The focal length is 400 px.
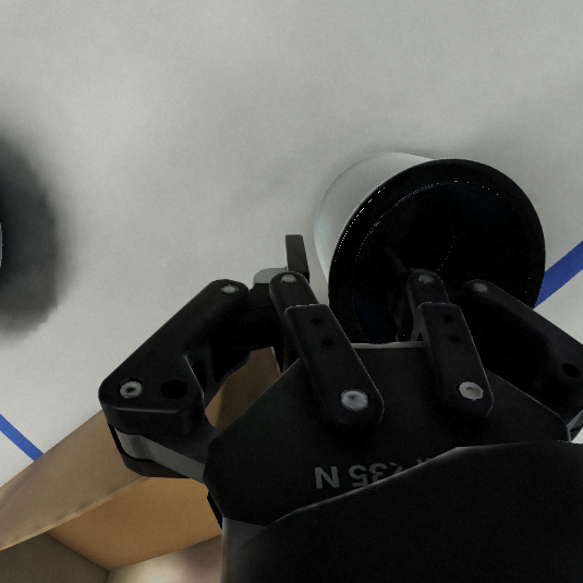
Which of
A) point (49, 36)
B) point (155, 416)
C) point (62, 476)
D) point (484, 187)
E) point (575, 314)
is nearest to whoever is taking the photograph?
point (155, 416)

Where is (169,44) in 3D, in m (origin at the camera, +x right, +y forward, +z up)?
(-0.068, 0.188, 0.142)

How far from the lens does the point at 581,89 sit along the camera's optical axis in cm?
20.5

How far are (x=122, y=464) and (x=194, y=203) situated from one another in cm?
15.4

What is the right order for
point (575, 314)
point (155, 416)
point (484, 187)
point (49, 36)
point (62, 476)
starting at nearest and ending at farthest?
point (155, 416)
point (484, 187)
point (49, 36)
point (62, 476)
point (575, 314)

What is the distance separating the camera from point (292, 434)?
74 millimetres

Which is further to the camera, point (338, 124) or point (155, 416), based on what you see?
point (338, 124)

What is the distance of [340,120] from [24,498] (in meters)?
0.367

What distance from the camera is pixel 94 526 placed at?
35.5 cm

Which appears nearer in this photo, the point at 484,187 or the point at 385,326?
the point at 484,187

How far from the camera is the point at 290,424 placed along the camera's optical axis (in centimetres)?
7.6

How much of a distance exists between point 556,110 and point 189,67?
242mm

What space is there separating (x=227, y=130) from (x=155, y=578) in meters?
0.460

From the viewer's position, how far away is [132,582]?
1.191ft

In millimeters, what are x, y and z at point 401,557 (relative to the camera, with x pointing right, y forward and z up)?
(11, 32, -26)

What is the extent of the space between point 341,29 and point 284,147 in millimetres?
79

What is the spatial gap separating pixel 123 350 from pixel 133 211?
0.102 meters

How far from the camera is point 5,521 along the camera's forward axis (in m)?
0.228

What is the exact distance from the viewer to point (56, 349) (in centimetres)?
26.2

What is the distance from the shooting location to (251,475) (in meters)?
0.065

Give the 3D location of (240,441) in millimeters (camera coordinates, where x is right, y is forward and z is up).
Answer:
(-10, 72, -29)

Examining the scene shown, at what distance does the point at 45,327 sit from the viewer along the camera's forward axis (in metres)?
0.255

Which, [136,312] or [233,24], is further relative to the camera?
[136,312]
